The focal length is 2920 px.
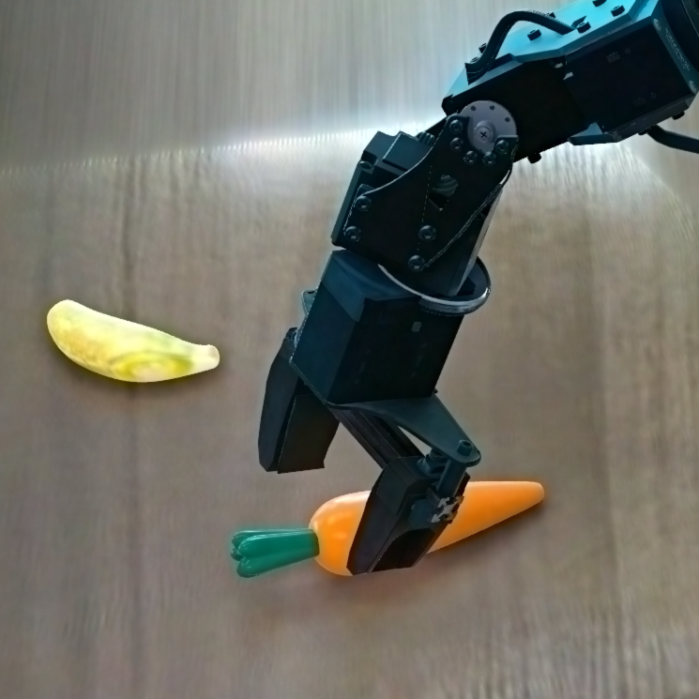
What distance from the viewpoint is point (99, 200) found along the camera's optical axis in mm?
1252

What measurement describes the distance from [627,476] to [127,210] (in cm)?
25.9

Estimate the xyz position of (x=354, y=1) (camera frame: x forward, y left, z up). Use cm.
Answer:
(134.5, -0.2, 16.0)

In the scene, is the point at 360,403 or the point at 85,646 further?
the point at 85,646

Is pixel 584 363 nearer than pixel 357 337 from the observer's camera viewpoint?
No

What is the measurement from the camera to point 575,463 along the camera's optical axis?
1132 mm

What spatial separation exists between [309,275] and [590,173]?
134 millimetres

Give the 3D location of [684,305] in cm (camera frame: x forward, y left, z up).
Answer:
(119.3, -13.7, 1.8)

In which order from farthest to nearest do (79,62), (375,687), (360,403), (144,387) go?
(79,62) > (144,387) > (375,687) > (360,403)

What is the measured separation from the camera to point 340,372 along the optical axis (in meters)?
0.967

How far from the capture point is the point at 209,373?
1.174 m

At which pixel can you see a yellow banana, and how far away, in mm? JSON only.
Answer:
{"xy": [143, 351], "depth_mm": 1158}

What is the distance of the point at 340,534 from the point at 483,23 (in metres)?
0.341

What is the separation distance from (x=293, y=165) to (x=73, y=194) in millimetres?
96

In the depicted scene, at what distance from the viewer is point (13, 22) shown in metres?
1.343

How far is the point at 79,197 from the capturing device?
125.4cm

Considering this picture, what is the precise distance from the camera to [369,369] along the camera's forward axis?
971 mm

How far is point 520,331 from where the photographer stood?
1.186 meters
